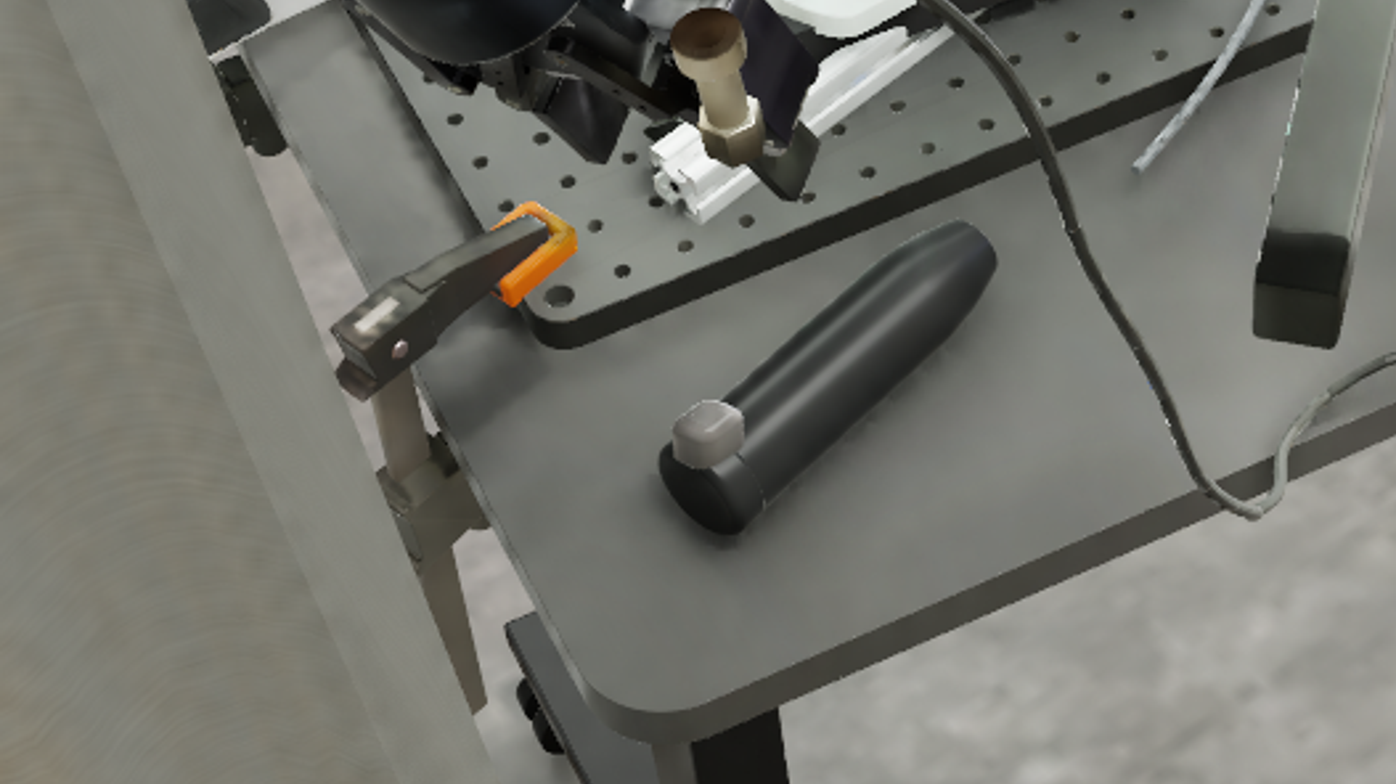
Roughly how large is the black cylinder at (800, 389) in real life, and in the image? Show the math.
Real size ≈ 15.2 cm
Endpoints: (678, 504), (975, 227)
Apparent size = √((975 - 678)² + (504 - 227)²) = 406 px
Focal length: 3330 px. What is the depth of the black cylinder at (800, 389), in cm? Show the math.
Depth = focal length × real size / apparent size = 3330 × 15.2 / 406 = 124.7 cm
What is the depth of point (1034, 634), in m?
2.200
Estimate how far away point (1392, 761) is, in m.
2.135
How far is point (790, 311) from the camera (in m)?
1.238
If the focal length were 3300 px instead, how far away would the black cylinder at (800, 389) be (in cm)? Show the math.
Depth = focal length × real size / apparent size = 3300 × 15.2 / 406 = 123.5 cm
